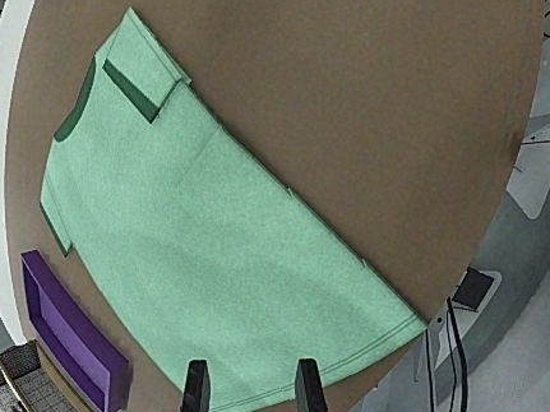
Q: Would you say pixel (158, 268) is left or right of the gripper?
A: Left
Q: Would you say pixel (434, 121) is left or right of the gripper?
A: Right
